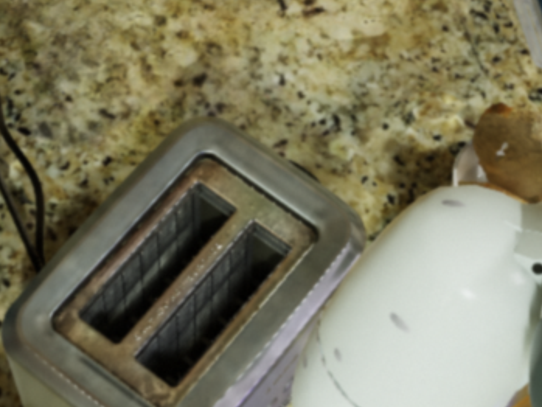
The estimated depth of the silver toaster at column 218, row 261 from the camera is 1170 mm.
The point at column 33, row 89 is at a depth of 1442 mm.
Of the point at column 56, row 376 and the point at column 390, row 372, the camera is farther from the point at column 56, row 376.
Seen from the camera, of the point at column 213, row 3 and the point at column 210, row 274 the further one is the point at column 213, row 3.
